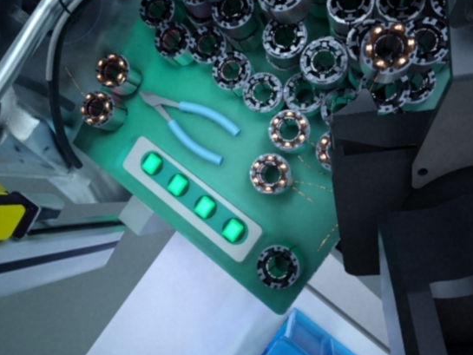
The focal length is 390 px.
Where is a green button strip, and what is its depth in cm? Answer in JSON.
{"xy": [183, 201], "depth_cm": 39.0}
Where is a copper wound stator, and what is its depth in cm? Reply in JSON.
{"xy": [286, 180], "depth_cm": 34.5}
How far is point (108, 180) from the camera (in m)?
0.472
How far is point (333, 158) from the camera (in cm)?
14.9
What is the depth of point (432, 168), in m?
0.134
